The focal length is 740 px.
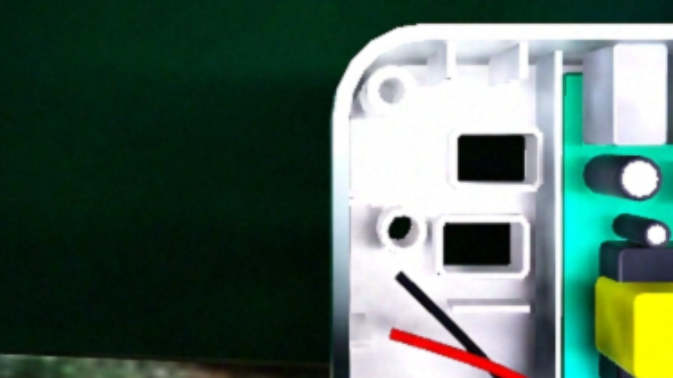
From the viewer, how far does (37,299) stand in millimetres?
182

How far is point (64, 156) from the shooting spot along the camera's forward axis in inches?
7.12

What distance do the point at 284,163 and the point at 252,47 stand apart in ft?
0.097

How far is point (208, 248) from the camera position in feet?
0.599

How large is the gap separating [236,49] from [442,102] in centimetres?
8.6

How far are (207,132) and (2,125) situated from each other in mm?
51

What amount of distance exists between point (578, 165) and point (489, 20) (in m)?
0.088

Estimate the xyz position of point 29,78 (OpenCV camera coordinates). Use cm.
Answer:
(-7.6, -2.7, 18.0)

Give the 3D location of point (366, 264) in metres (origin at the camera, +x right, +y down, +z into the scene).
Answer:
(0.004, 0.011, 0.109)

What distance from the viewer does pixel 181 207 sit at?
0.182 meters

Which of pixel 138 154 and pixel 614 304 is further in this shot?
pixel 138 154

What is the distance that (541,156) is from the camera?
0.347ft

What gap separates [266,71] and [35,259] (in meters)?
0.073

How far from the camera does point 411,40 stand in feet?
0.289

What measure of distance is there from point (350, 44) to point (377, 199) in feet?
0.267

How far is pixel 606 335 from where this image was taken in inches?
3.88

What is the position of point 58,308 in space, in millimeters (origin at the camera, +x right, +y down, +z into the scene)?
(-68, 29, 183)

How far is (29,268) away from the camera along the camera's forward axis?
18.2cm

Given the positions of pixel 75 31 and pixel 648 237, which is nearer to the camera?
pixel 648 237

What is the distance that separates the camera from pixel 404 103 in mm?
95

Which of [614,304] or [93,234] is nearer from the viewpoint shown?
[614,304]
